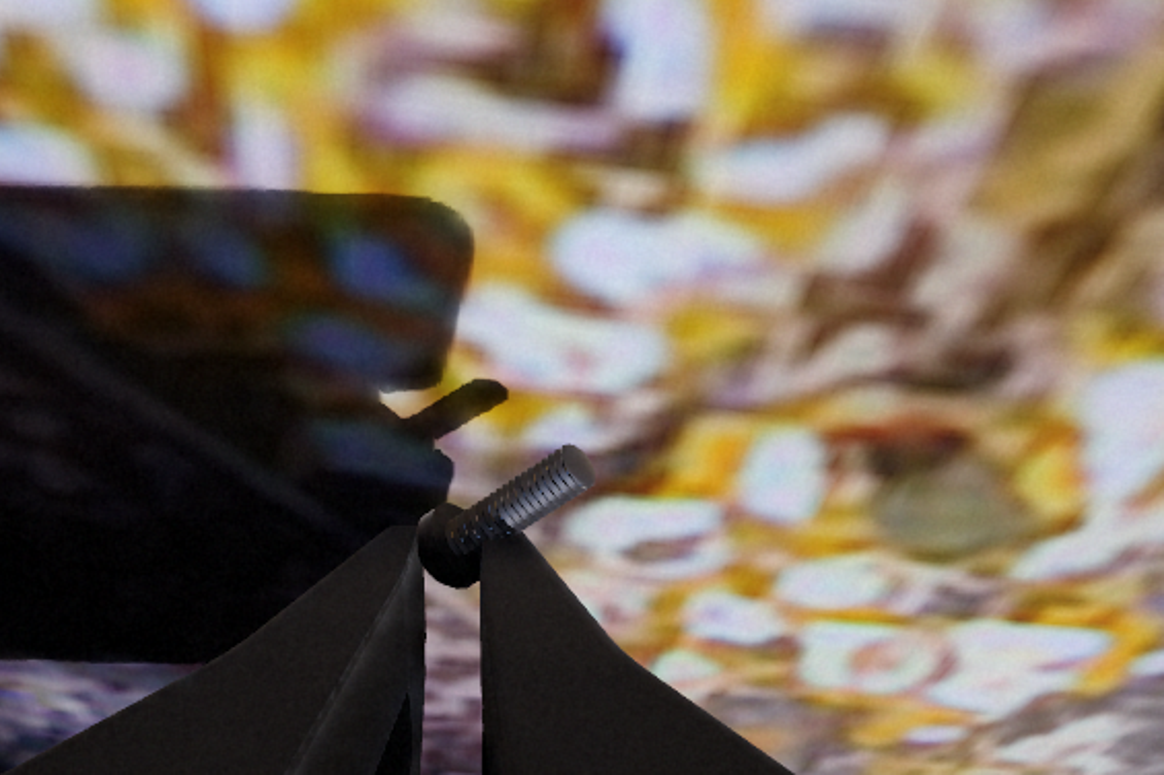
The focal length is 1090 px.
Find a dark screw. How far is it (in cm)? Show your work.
Pixel: (441, 545)
Opposite edges: (423, 566), (587, 457)
Span in the image = sqrt((587 - 423)**2 + (566 - 457)**2) = 197 px
Actual span ~ 1.6 cm
Distance = focal length * actual span / span in the image = 1090 * 1.6 / 197 = 8.9 cm
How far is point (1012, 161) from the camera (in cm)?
7.5
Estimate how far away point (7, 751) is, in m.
0.156
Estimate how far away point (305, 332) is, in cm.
9.0
